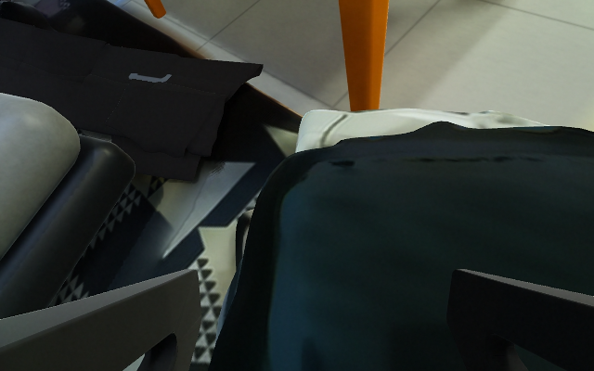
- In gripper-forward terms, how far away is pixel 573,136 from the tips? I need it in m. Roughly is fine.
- 0.17m from the fingertips.
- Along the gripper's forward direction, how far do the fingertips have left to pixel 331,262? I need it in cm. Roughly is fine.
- About 11cm, forward only.
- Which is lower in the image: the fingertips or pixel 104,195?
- The fingertips are lower in the image.
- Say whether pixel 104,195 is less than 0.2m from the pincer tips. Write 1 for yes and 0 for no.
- 0
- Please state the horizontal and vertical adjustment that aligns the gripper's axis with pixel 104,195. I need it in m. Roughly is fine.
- Shift 0.24m left and 0.06m down.
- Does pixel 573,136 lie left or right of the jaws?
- Confirmed: right.
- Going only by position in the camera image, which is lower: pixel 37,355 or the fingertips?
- Pixel 37,355 is lower in the camera image.
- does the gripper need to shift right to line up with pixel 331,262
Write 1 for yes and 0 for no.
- 1
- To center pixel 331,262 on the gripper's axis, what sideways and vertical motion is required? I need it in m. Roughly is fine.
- Go 0.01m right and 0.05m down.
